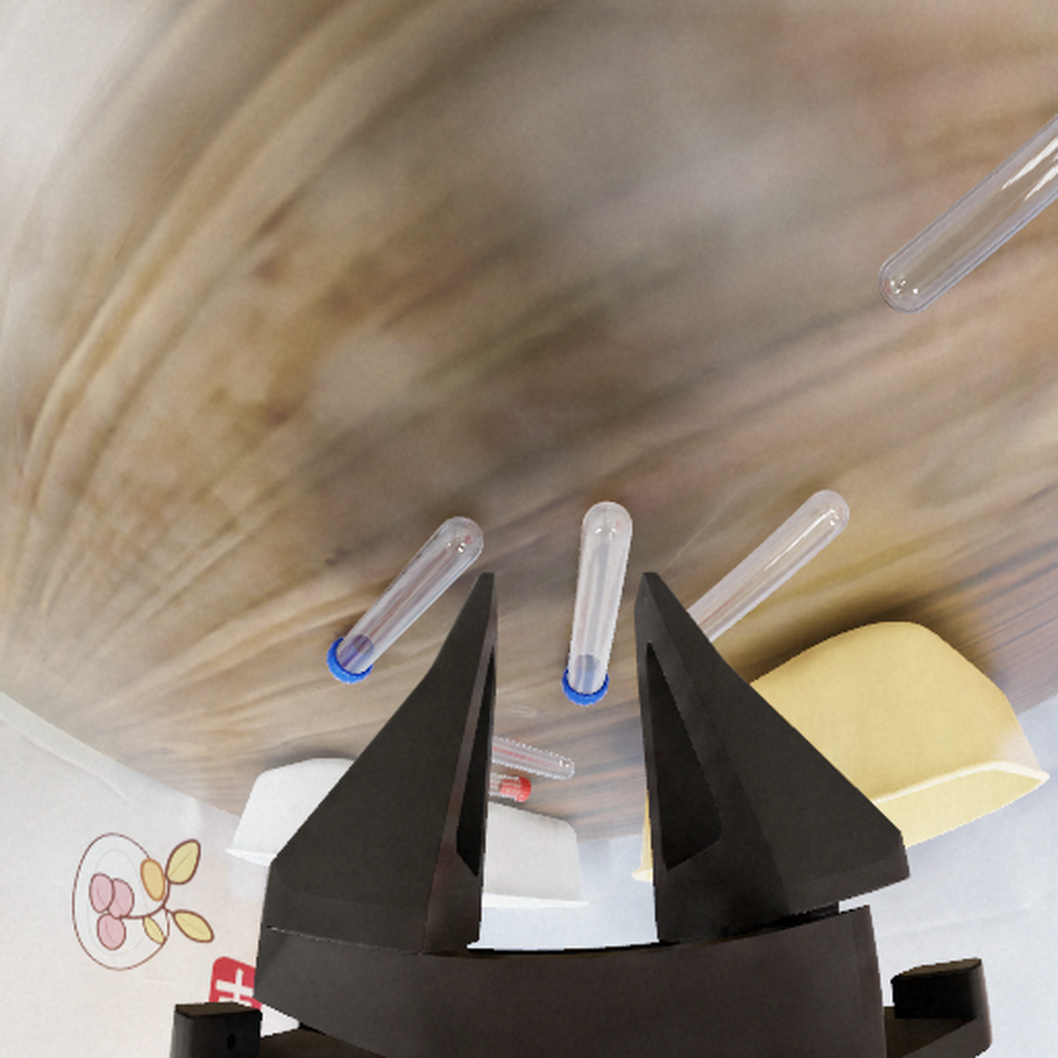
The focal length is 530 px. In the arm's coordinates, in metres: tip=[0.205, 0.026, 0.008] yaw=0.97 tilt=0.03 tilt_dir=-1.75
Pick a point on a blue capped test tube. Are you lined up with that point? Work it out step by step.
Blue capped test tube: pixel (594, 639)
Going straight down, the gripper lands at: (566, 532)
Offset right in the picture ≈ 0.009 m
Offset up in the picture ≈ -0.029 m
Picture right, in the arm's axes = (cos(yaw), sin(yaw)) = (cos(0.97), sin(0.97)) = (0.565, 0.825)
Picture up, in the arm's axes = (-sin(yaw), cos(yaw)) = (-0.825, 0.565)
Move = offset right × picture right + offset up × picture up = 0.009 × (0.565, 0.825) + (-0.029) × (-0.825, 0.565) = (0.029, -0.009) m
New position = tip + move = (0.205, 0.026) + (0.029, -0.009) = (0.234, 0.017) m
Distance to move = √(0.029² + (-0.009)²) = 0.030 m
Lined up (within 0.02 m)? 0.030 ≥ 0.02, so no
